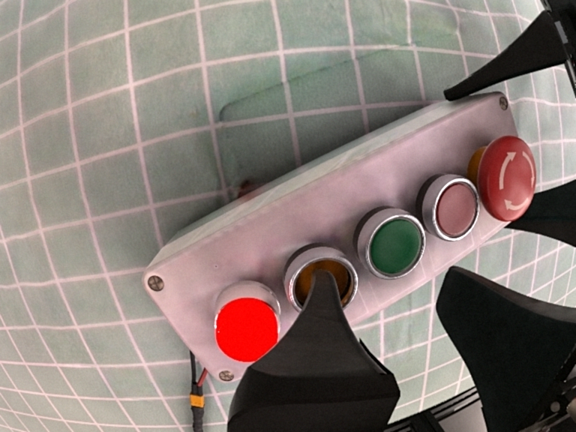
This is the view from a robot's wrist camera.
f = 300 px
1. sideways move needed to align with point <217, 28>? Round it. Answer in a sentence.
In the left-right direction, point <217, 28> is displaced from the claw by 8 centimeters left.
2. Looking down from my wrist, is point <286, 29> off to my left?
yes
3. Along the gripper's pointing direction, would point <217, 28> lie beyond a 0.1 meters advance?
no
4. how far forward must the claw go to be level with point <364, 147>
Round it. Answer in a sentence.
Point <364, 147> lies ahead of the gripper tips, along the gripper axis, by 3 centimeters.
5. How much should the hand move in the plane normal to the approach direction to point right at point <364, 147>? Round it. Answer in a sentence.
The alignment correction needed for point <364, 147> in the gripper frame is 1 centimeter left and 5 centimeters up.
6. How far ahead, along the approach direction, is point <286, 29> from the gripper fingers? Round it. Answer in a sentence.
Looking down the gripper's axis, the fingertips are behind point <286, 29> by 8 centimeters.
